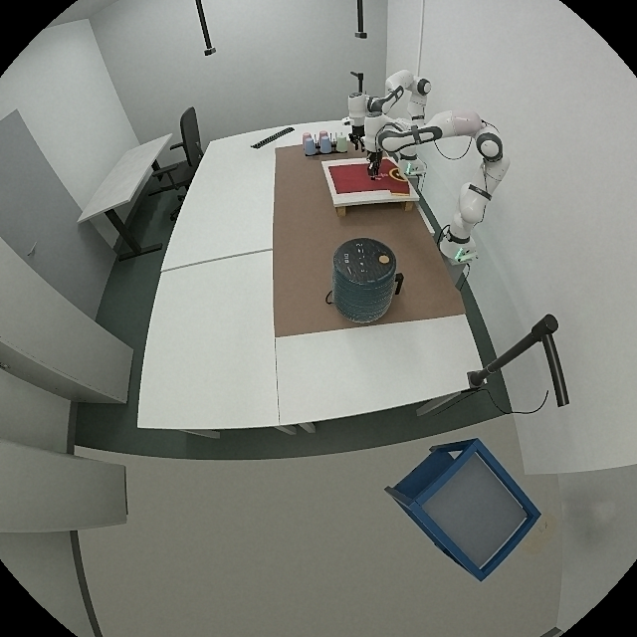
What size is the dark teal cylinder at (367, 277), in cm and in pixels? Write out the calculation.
Real span: about 30.8 cm
Edge pixels: (367, 238), (367, 322)
Span in pixels = 322 - 238 = 84 px
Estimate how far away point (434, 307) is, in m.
1.076
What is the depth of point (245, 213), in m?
1.434
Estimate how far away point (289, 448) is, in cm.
153.4
